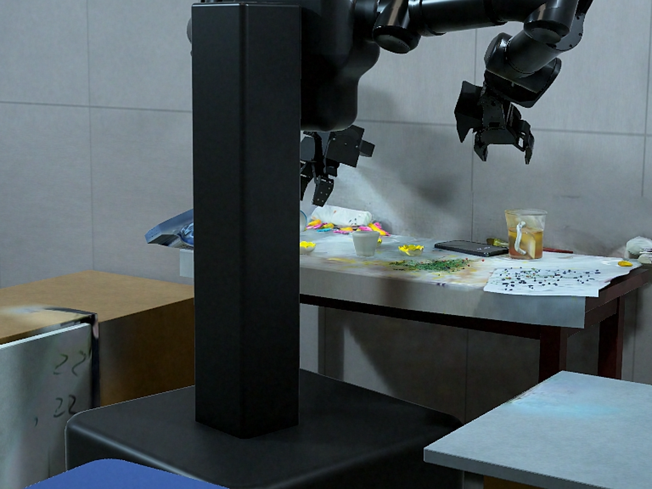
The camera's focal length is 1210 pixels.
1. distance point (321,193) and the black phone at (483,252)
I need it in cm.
37 cm.
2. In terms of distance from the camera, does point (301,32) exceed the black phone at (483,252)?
No.
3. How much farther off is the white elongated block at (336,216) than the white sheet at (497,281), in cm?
62 cm.
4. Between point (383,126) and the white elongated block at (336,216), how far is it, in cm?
24 cm.
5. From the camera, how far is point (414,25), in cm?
213 cm.
